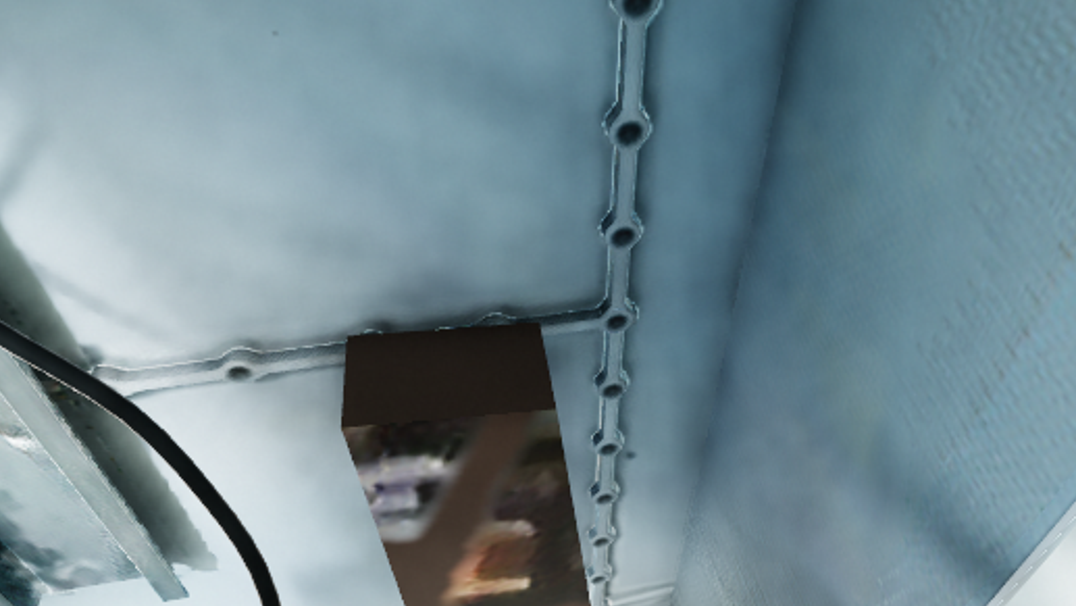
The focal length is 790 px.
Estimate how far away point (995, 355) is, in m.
0.080
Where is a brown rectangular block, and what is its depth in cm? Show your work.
Location: (500, 480)
Endpoints: (377, 530), (572, 495)
Span in pixels = sqrt((572 - 377)^2 + (530 - 495)^2) = 198 px
True span ≈ 3.5 cm
Depth = focal length * true span / span in pixels = 790 * 3.5 / 198 = 14.0 cm
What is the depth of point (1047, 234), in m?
0.071
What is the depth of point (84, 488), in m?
0.136
